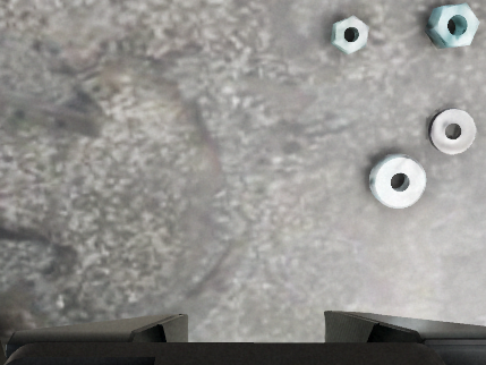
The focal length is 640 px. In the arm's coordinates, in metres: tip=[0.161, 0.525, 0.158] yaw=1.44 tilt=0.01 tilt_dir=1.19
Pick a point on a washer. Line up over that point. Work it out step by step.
Washer: at (399, 194)
Going straight down, the gripper lands at: (246, 249)
Offset right in the image ≈ 0.061 m
Offset up in the image ≈ 0.024 m
Image right, in the arm's axes = (cos(yaw), sin(yaw)) = (cos(1.44), sin(1.44)) = (0.130, 0.991)
Image up, in the arm's axes = (-sin(yaw), cos(yaw)) = (-0.991, 0.130)
Move = offset right × image right + offset up × image up = 0.061 × (0.130, 0.991) + 0.024 × (-0.991, 0.130) = (-0.016, 0.064) m
New position = tip + move = (0.161, 0.525) + (-0.016, 0.064) = (0.145, 0.589) m
Distance to move = √((-0.016)² + 0.064²) = 0.066 m
Already lined up (within 0.02 m)? 0.066 ≥ 0.02, so no
